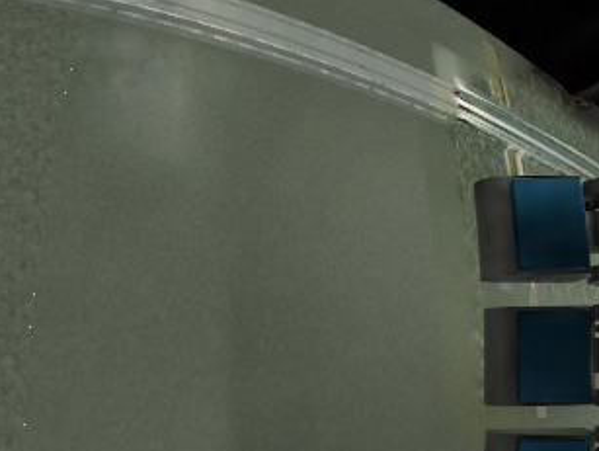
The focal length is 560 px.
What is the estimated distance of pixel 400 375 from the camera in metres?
0.675

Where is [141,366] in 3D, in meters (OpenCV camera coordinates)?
(-0.149, 0.130, 0.503)

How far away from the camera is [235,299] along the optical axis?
0.584m

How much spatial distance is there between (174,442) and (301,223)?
294 mm

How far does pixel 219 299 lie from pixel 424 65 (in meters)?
0.589

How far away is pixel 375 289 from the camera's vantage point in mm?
697

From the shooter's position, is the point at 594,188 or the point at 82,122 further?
the point at 82,122

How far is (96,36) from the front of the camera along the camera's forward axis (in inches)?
23.62

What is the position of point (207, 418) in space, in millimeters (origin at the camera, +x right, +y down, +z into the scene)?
(-89, 187, 521)

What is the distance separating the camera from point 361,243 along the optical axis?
0.711 meters

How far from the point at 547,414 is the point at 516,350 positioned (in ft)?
2.725

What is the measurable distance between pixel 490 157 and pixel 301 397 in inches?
23.09

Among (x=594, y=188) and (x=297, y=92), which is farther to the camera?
(x=297, y=92)

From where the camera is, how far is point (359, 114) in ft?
2.606

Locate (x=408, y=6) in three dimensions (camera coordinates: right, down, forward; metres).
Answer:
(0.202, -0.408, 0.983)

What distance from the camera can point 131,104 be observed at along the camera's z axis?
1.953 feet

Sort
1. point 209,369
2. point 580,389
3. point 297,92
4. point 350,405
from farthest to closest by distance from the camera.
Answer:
point 297,92 > point 350,405 > point 209,369 > point 580,389

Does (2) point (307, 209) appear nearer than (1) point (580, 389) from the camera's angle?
No

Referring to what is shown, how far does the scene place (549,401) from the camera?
0.394ft

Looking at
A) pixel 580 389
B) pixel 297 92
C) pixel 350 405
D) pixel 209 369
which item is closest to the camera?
pixel 580 389

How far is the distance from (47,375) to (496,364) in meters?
0.433

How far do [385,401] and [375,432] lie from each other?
0.136ft

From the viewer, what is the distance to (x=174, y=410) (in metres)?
0.505
